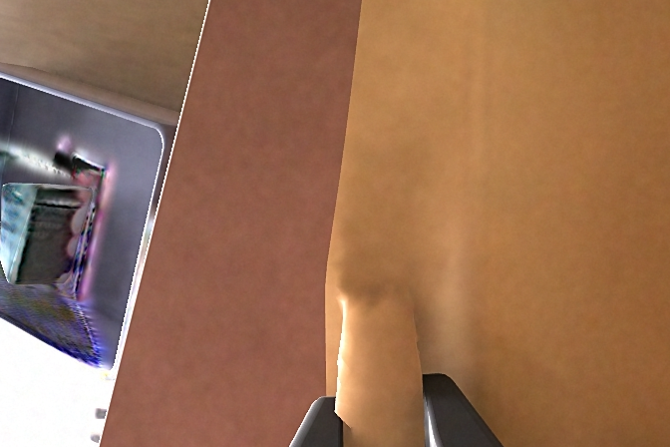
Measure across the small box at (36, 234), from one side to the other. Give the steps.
Physical size ≈ 13.0 cm
Edge pixels: (0, 233), (79, 236)
Apparent size = √((79 − 0)² + (236 − 233)²) = 79 px
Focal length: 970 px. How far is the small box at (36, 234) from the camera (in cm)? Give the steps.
Distance from the camera = focal length × physical size / apparent size = 970 × 13.0 / 79 = 159.6 cm
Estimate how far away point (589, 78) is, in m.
0.101
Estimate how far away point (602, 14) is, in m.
0.100
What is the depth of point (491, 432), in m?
0.092
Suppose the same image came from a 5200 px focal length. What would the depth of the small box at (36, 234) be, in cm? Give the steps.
Distance from the camera = focal length × physical size / apparent size = 5200 × 13.0 / 79 = 855.7 cm
